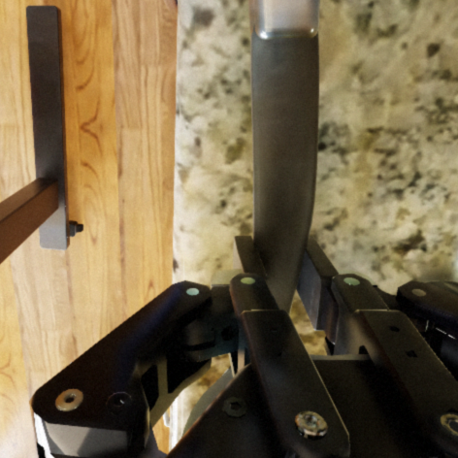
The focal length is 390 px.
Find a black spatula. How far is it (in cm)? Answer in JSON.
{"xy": [271, 81], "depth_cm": 13.2}
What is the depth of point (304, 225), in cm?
14.7
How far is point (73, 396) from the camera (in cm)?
7.8
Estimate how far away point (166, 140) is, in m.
1.088
